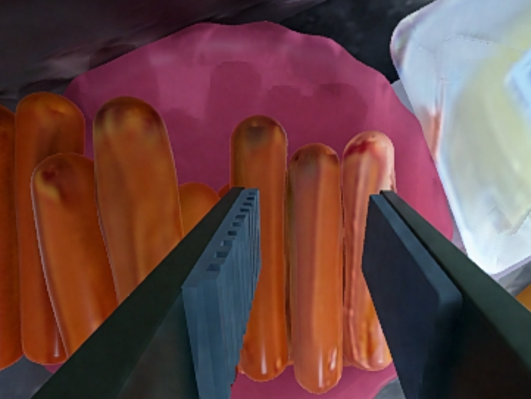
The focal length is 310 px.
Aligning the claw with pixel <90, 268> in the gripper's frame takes 0.081 metres left and 0.024 metres down.
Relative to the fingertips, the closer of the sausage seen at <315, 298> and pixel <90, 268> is the sausage seen at <315, 298>.
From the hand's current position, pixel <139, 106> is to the left.
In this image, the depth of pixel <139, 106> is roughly 0.104 metres.
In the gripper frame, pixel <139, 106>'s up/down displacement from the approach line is 0.031 metres up.
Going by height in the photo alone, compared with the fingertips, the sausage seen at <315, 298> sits lower.
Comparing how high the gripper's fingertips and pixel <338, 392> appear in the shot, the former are higher.
